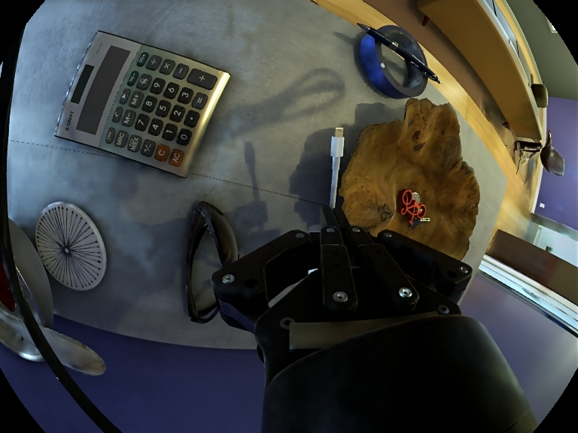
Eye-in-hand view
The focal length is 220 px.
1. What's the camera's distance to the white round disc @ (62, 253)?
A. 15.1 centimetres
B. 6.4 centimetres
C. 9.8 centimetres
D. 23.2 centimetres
A
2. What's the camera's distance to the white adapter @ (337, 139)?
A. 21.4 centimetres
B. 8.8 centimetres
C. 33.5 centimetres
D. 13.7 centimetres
D
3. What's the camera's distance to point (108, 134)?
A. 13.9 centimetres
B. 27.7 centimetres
A
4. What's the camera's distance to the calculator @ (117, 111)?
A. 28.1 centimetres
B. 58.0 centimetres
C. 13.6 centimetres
C
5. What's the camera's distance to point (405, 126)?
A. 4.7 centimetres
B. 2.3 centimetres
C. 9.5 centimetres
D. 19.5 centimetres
D
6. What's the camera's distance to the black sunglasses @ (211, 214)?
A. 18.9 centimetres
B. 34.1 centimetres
A
